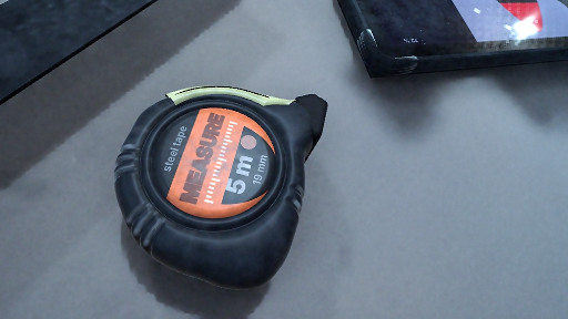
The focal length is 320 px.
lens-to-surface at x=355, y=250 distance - 13.3 cm
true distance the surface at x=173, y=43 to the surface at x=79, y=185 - 8.1 cm
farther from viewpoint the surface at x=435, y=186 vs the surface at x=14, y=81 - The surface at x=435, y=186
